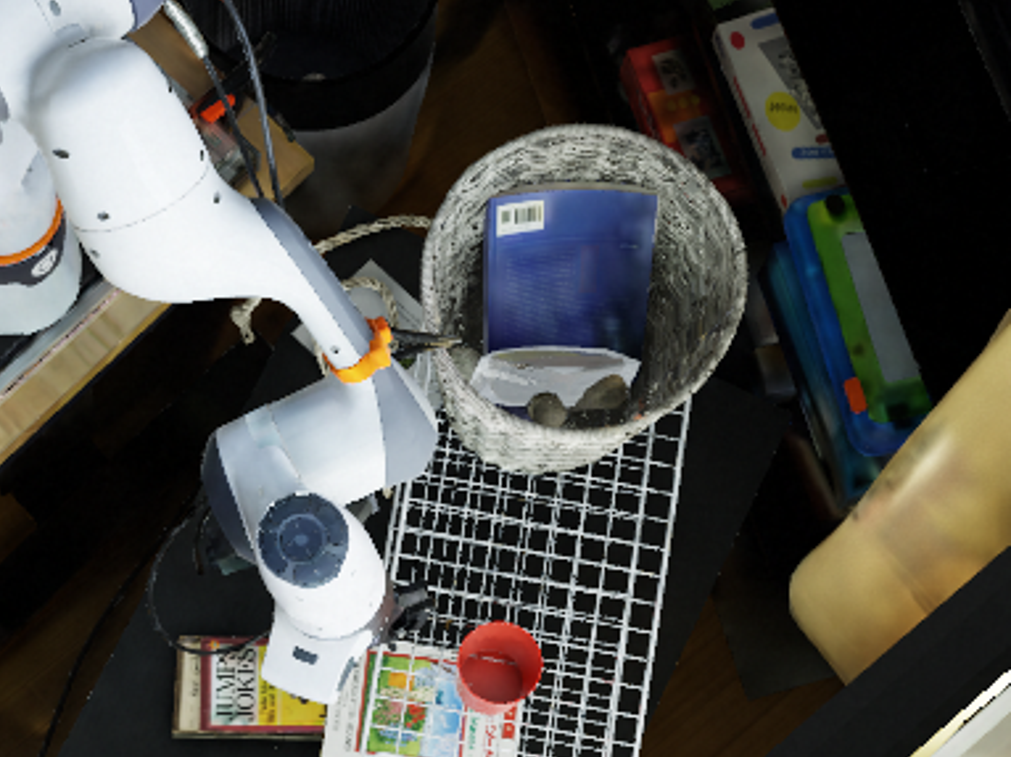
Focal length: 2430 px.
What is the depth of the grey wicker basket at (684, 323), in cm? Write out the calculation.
Real size ≈ 28.7 cm
Edges: (435, 378), (717, 190)
Size in the image = √((717 - 435)² + (378 - 190)²) = 339 px
Distance = focal length · real size / size in the image = 2430 · 28.7 / 339 = 205.7 cm
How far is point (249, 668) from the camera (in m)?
2.58
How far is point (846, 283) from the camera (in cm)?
278.6
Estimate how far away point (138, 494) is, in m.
3.04
